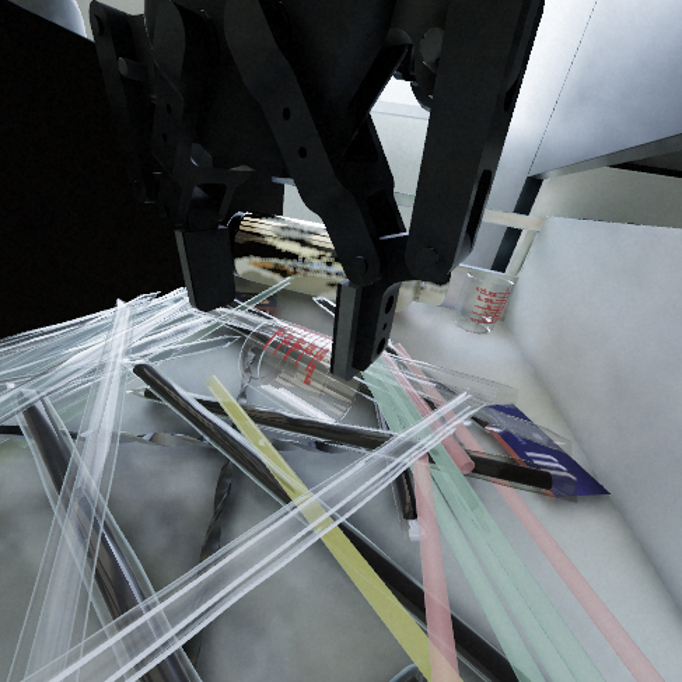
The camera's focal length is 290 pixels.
Prompt: Pixel (469, 237) is further than the clear straws at pixel (142, 626) by how much in inches?
Response: 1.0 inches

Prompt: Tell me the distance from the viewpoint to the green straw at pixel (511, 566). Report lengths in inches.
Response: 3.2 inches

Prompt: Report the depth value at the pink straw at pixel (513, 499). Report lengths in inches.
Response: 4.2 inches

Prompt: quick q: pixel (381, 121) farther from cam than the clear straw at pixel (171, 355)? True or false?
Response: true

Prompt: Pick the farther one: pixel (588, 509) or pixel (217, 542).
Response: pixel (588, 509)

Prompt: Give the depth of pixel (171, 66) relative to the camera. Report lengths in inches.
Response: 3.1 inches

Prompt: How much is the distance from the clear straws at pixel (142, 626) to pixel (17, 39) in inches?
Response: 9.0 inches

